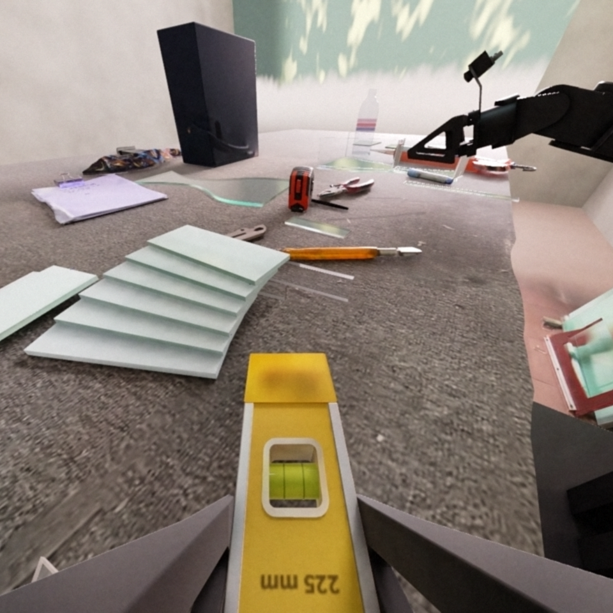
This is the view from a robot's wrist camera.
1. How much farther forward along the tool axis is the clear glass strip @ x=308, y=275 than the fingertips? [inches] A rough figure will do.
Approx. 6 inches
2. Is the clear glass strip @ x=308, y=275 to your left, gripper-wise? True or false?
False
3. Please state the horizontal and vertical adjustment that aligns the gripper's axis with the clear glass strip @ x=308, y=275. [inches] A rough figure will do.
Right 1 inch; up 5 inches
